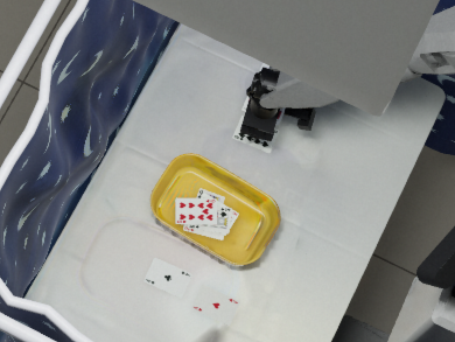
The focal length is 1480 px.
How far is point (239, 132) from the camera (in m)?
3.157
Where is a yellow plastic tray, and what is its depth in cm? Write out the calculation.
Pixel: (193, 168)
Endpoints: (161, 177), (269, 242)
Apparent span = √((269 - 161)² + (242 - 177)²) = 126 px
True span ≈ 25.9 cm
Distance from the camera = focal length · true span / apparent span = 1480 · 25.9 / 126 = 304.2 cm
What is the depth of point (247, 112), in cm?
299.9
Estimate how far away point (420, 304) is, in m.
2.301
